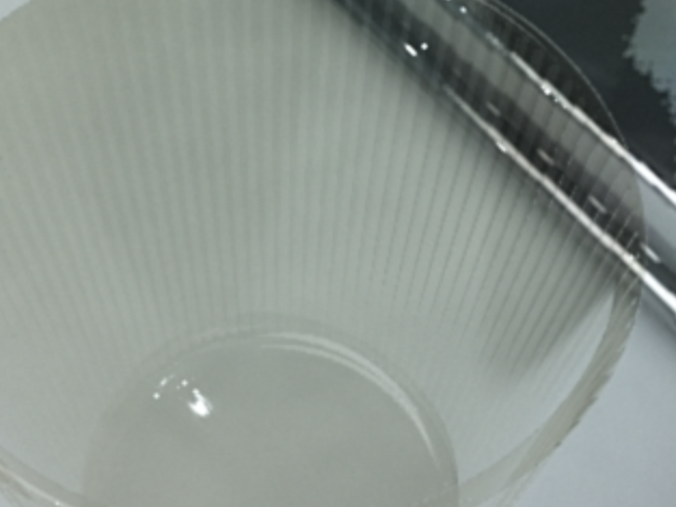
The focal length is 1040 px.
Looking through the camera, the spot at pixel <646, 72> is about 0.242 metres away.
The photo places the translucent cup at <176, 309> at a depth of 0.201 metres.
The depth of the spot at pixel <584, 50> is 0.245 metres.
